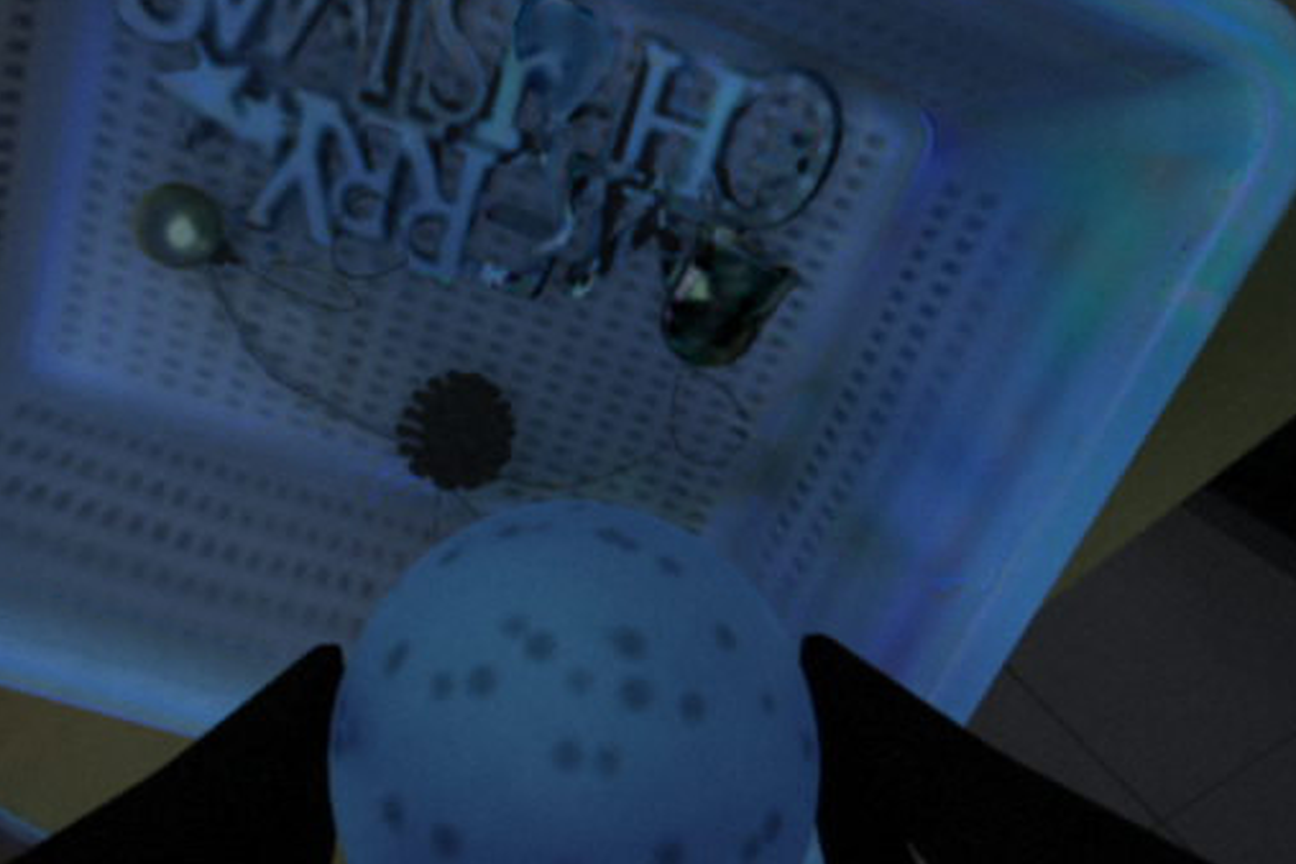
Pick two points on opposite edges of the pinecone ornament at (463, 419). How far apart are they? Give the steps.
Real size: about 3.7 cm
Endpoints: (430, 477), (487, 381)
Size in pixels = sqrt((487 - 430)^2 + (477 - 381)^2) = 112 px
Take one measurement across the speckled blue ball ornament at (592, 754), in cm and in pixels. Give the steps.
Real size: about 5.3 cm
Endpoints: (327, 754), (820, 754)
Size in pixels = 820 - 327 = 493 px
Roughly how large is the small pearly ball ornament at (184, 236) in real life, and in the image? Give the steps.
Real size: about 2.6 cm
Endpoints: (181, 184), (186, 268)
Size in pixels = sqrt((186 - 181)^2 + (268 - 184)^2) = 84 px
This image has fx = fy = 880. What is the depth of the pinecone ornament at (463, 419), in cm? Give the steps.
Depth = focal length * real size / size in pixels = 880 * 3.7 / 112 = 29.1 cm
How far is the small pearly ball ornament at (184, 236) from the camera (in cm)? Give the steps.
Depth = focal length * real size / size in pixels = 880 * 2.6 / 84 = 27.2 cm
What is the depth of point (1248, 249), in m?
0.203
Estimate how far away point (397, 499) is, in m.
0.330
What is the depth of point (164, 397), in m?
0.315
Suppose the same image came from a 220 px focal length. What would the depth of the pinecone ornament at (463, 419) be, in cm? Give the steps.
Depth = focal length * real size / size in pixels = 220 * 3.7 / 112 = 7.3 cm
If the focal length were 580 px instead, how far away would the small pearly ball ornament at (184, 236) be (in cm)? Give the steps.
Depth = focal length * real size / size in pixels = 580 * 2.6 / 84 = 18.0 cm
